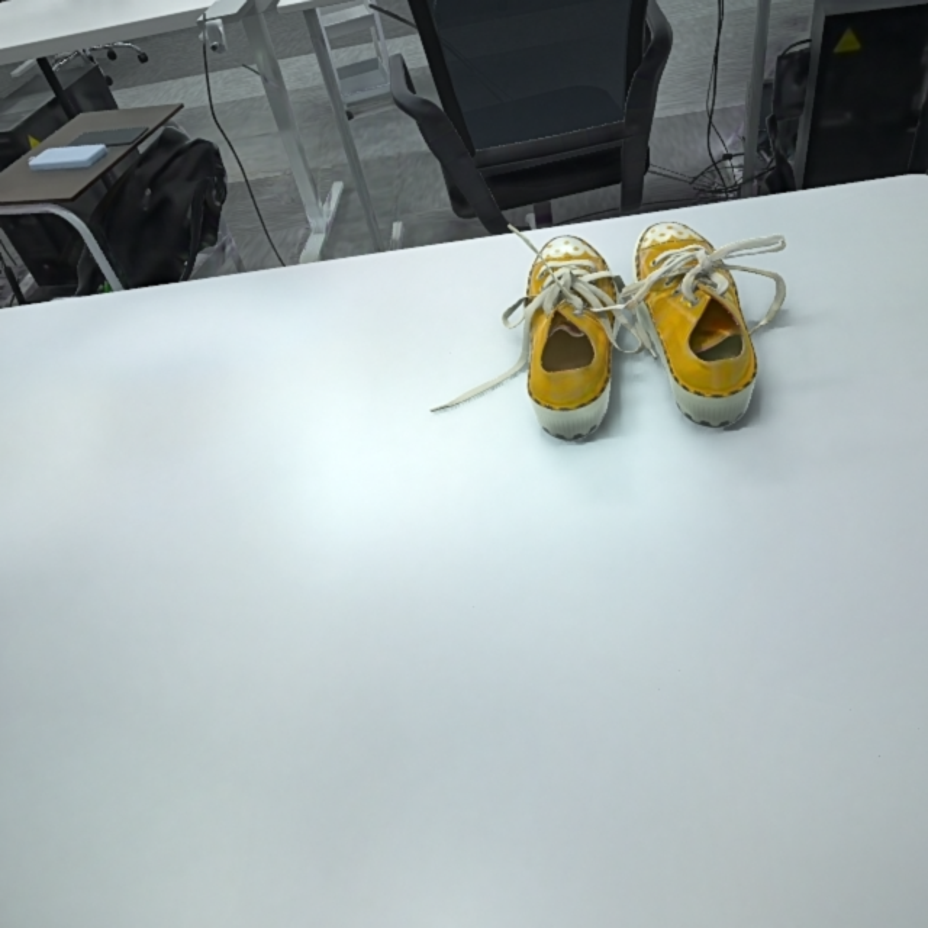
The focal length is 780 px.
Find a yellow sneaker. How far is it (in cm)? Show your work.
Position in the image: (585, 342)
Edge pixels: (529, 365), (611, 368)
Apparent size = √((611 − 529)² + (368 − 365)²) = 82 px
Real size ≈ 6.4 cm
Depth = focal length × real size ÷ apparent size = 780 × 6.4 ÷ 82 = 60.9 cm
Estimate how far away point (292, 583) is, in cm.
55.8
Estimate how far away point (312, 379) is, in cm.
73.2
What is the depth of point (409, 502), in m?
0.59
